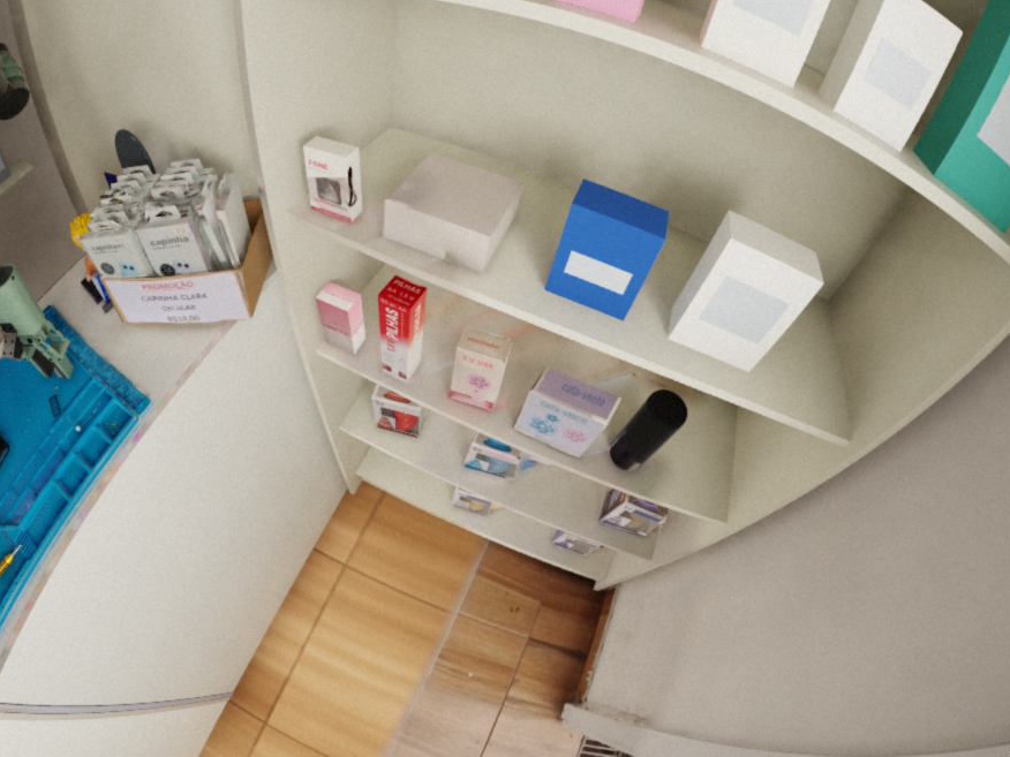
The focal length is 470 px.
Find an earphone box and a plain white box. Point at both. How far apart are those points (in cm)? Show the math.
Earphone box: pixel (334, 166), depth: about 55.2 cm
Plain white box: pixel (415, 212), depth: about 56.0 cm
Gap in the image plane: about 12.4 cm
Depth gap = 56.0 - 55.2 = 0.8 cm
Total distance = sqrt(gap in the image plane^2 + depth gap^2) = sqrt(12.4^2 + 0.8^2) = 12.4 cm
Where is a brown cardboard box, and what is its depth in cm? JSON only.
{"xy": [234, 296], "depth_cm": 57.1}
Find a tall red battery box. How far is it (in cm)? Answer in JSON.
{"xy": [396, 360], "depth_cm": 81.1}
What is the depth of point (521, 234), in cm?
65.4
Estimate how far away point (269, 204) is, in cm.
57.3
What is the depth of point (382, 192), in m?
0.67
